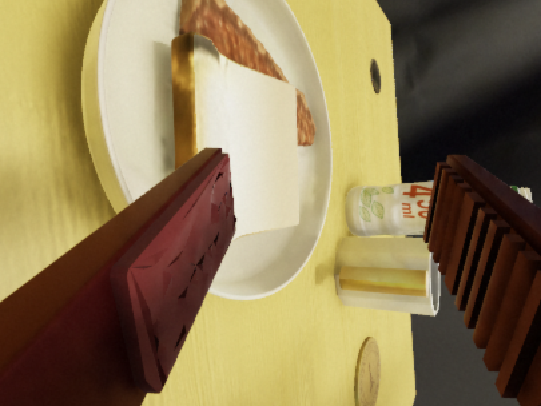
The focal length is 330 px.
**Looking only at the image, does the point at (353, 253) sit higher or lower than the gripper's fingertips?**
lower

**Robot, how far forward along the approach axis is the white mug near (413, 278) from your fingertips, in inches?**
6.4 inches

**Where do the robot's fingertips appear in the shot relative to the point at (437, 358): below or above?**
above

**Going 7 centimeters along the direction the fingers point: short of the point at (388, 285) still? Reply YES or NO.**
YES

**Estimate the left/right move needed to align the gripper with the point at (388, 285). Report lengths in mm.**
58 millimeters to the right

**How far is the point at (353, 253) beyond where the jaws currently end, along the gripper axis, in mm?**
236 millimeters

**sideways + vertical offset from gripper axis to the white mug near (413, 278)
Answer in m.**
0.079 meters to the right, then 0.156 meters down

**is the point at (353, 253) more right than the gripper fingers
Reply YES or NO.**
YES

